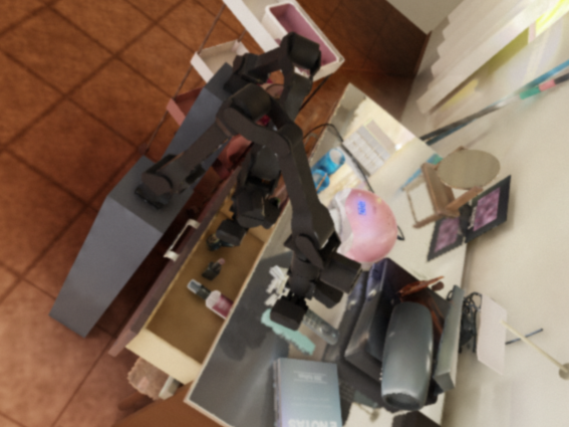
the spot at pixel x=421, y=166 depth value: 1.65 meters
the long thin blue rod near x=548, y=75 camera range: 1.77 meters
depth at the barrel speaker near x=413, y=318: 1.06 meters
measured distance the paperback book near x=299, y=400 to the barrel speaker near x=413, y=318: 0.30 meters
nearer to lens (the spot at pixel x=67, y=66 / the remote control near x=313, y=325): The remote control near x=313, y=325
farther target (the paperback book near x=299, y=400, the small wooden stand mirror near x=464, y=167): The small wooden stand mirror
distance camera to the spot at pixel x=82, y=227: 1.83 meters
